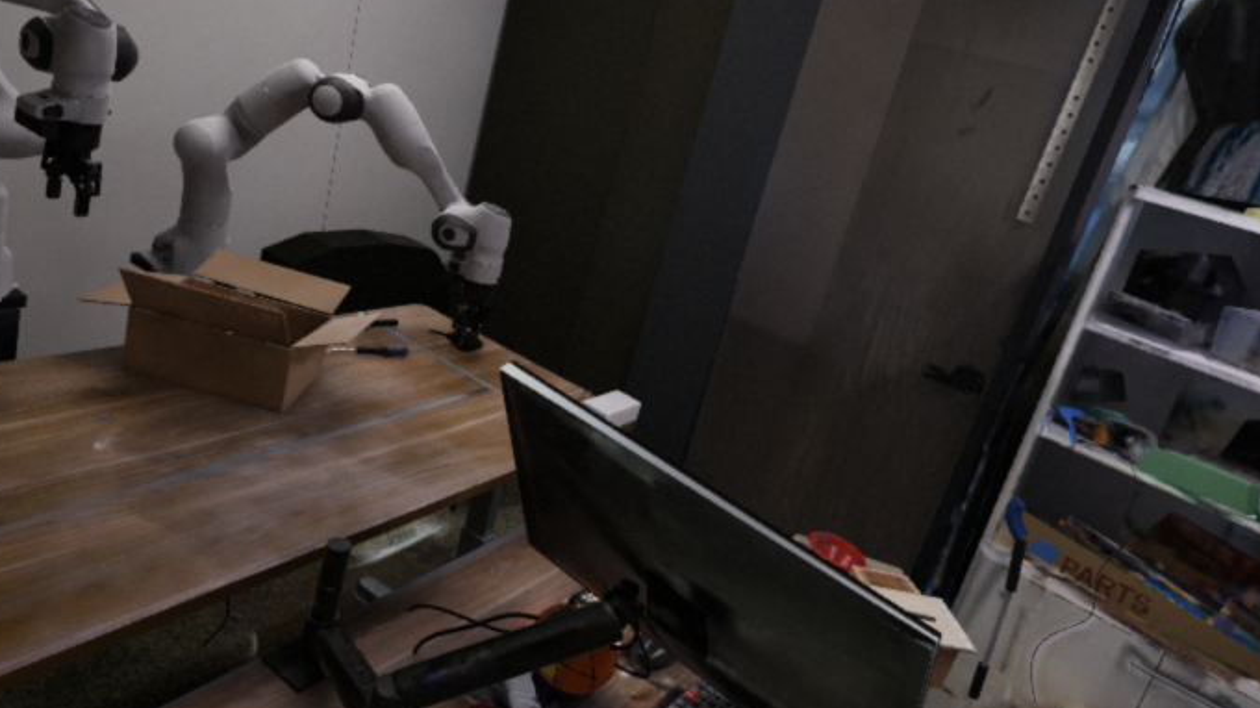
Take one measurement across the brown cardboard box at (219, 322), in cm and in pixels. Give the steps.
Physical span ≈ 43.6 cm
Edges: (98, 289), (325, 352)
Apparent span = √((325 - 98)² + (352 - 289)²) = 236 px
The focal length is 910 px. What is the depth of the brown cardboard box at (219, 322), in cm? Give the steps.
Depth = focal length · physical span / apparent span = 910 · 43.6 / 236 = 168.1 cm
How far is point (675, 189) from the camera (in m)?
3.304
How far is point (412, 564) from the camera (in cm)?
281.5
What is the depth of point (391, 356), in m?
2.087
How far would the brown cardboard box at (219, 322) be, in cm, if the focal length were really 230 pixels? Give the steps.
Depth = focal length · physical span / apparent span = 230 · 43.6 / 236 = 42.5 cm
